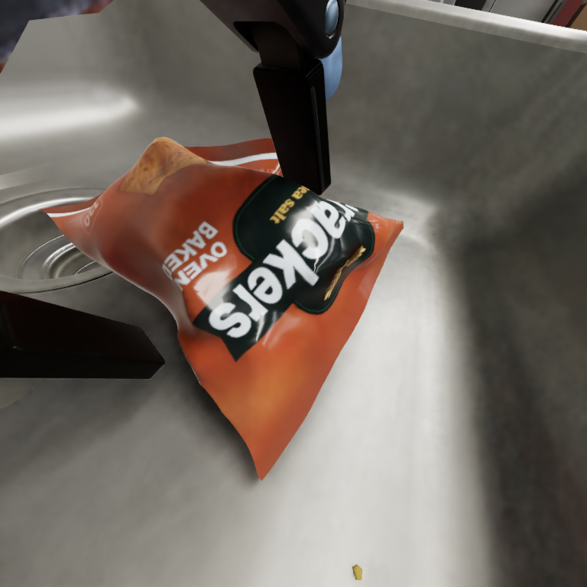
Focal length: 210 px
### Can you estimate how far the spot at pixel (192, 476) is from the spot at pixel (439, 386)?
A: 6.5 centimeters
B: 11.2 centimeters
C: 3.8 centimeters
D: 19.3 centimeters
B: 11.2 centimeters

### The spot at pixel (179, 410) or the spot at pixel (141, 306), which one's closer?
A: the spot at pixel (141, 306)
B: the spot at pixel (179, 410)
B: the spot at pixel (179, 410)

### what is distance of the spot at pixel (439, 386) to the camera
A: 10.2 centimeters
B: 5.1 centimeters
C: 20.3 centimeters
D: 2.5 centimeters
A: 10.2 centimeters

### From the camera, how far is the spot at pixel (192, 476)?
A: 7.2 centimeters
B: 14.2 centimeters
A: 7.2 centimeters

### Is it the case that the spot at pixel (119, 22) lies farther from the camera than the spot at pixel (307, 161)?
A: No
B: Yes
B: Yes

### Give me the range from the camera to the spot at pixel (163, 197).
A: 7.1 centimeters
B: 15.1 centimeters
A: 7.1 centimeters

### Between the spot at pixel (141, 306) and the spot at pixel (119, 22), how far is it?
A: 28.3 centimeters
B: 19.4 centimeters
A: 28.3 centimeters

